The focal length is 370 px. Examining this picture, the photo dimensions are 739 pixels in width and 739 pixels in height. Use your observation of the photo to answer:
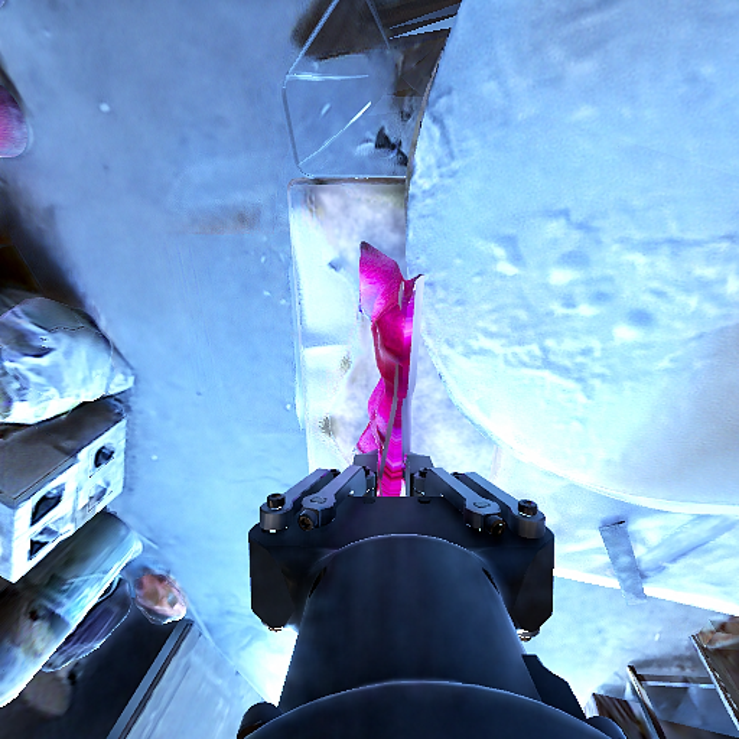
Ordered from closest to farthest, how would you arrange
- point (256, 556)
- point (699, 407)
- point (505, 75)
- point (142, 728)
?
point (256, 556) < point (505, 75) < point (699, 407) < point (142, 728)

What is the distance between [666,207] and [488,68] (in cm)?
10.8

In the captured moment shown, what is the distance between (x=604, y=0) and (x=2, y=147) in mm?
1187

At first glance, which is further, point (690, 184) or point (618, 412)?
point (618, 412)

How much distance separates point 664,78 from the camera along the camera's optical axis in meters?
0.161

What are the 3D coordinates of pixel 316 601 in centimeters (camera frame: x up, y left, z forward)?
(-4.9, 1.1, 7.8)

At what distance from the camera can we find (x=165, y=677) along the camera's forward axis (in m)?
1.535

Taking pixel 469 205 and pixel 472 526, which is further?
pixel 469 205

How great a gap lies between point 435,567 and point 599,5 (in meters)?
0.224

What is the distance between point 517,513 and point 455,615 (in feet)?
0.189

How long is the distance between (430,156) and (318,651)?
20.7 cm

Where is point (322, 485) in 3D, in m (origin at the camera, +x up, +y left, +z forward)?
(-0.044, 0.018, 0.140)

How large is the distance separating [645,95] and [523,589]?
0.208m

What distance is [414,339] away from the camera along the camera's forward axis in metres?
0.167

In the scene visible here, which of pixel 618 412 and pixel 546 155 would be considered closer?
pixel 546 155

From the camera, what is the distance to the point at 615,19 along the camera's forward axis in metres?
0.156

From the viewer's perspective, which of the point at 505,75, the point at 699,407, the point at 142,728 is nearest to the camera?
the point at 505,75

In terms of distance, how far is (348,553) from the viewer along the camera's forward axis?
0.086m

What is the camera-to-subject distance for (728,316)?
197mm

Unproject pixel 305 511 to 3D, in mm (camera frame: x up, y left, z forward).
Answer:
(-43, 19, 112)

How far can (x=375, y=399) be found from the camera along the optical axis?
237 millimetres

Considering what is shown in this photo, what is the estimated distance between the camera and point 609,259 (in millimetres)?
195

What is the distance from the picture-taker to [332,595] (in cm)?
7.4
